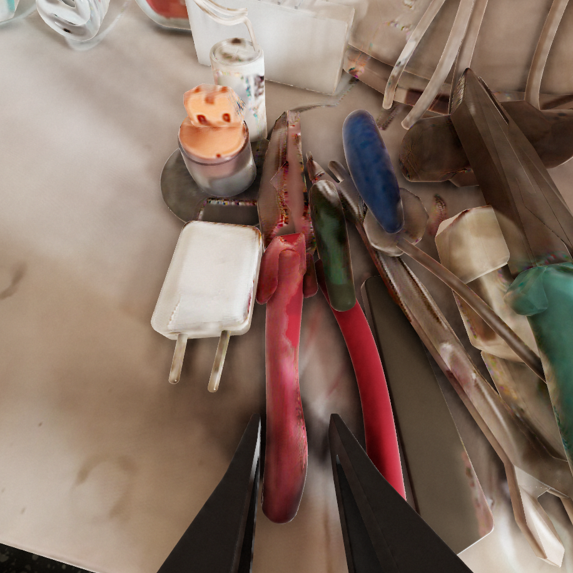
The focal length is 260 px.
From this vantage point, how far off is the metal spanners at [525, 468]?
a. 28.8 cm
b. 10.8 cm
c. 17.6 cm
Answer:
b
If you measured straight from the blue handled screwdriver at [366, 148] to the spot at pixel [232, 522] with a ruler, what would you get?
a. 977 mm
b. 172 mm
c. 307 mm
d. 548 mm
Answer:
b
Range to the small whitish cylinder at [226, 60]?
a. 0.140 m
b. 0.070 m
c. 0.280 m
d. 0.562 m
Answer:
a
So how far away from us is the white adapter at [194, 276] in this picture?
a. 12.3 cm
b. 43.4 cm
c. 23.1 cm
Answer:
a
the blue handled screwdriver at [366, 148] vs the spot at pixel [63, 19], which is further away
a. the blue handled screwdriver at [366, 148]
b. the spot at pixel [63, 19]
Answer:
b
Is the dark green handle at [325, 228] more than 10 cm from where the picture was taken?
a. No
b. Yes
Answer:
b
